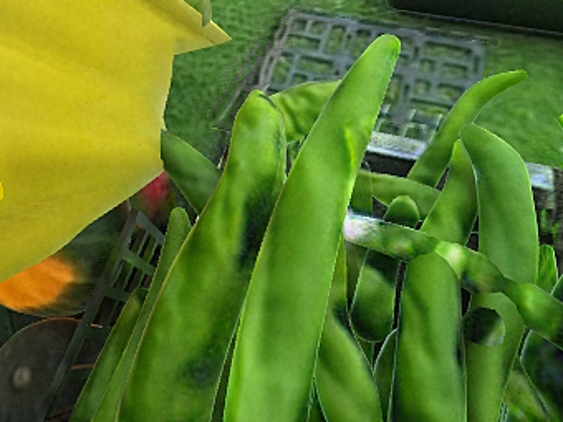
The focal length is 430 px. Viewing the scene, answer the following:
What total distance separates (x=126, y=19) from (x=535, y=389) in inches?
9.37

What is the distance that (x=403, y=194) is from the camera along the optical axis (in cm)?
27.5

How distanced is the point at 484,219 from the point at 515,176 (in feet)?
0.083

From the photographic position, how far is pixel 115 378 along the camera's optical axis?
209 mm

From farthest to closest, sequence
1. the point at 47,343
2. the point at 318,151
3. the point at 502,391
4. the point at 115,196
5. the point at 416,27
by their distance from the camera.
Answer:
the point at 416,27, the point at 47,343, the point at 502,391, the point at 115,196, the point at 318,151

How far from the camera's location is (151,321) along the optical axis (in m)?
0.175

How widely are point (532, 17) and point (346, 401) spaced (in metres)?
0.373

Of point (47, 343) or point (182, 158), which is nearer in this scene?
point (182, 158)

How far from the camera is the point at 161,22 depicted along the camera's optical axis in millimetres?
189

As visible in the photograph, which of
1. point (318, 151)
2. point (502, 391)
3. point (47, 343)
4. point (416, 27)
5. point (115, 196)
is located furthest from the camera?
point (416, 27)

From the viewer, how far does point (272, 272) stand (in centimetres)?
13.1

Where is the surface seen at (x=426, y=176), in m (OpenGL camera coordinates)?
(0.090, 0.024, -0.282)

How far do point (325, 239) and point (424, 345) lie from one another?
0.088m

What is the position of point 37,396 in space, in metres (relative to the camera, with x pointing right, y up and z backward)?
(-0.142, -0.105, -0.255)

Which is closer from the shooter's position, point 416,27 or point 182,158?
point 182,158

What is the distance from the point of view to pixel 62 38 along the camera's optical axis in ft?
0.394

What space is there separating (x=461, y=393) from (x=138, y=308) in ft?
0.537

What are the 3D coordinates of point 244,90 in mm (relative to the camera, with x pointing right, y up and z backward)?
(-36, 113, -385)

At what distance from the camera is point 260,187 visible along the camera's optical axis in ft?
0.619

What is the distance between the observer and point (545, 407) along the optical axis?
0.215m

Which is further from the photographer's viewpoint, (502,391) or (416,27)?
(416,27)

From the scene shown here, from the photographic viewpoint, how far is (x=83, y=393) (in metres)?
0.227

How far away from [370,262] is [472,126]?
0.092 metres
